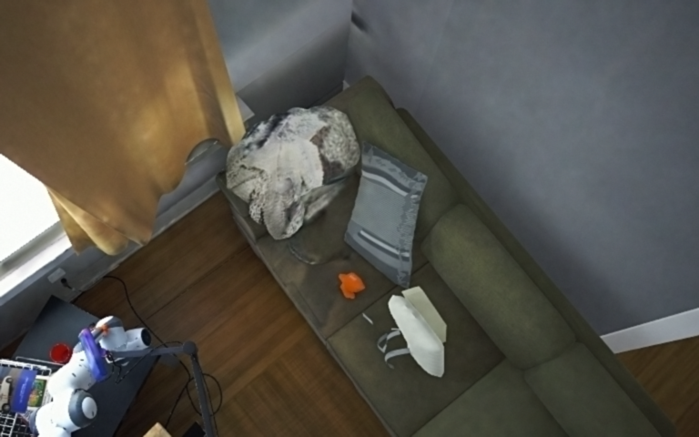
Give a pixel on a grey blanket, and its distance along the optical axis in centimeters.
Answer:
[290,163], 269.6 centimeters

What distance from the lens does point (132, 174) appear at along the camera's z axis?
229.7 cm

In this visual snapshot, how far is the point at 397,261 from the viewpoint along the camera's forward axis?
2.842 metres

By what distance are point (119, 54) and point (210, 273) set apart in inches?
69.38

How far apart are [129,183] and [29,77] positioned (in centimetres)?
87.3

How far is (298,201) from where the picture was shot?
282.7 centimetres

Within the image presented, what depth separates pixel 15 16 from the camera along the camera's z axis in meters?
1.331

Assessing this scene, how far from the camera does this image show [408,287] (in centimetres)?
291.7

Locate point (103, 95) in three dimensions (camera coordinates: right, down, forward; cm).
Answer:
(-70.3, -35.2, 183.7)

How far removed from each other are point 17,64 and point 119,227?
972mm

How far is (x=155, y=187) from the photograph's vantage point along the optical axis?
2.589m

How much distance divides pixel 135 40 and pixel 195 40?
22.3 cm

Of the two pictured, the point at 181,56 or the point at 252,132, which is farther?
the point at 252,132

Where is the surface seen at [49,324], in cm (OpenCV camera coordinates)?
(-130.1, 46.0, 279.1)

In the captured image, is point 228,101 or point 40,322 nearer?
point 228,101

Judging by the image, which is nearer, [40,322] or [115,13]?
[115,13]

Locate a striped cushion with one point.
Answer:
(387,207)

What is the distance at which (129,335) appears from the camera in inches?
97.10

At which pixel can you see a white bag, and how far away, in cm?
[433,349], 252.1 cm

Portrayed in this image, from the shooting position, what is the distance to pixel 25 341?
276.3 centimetres
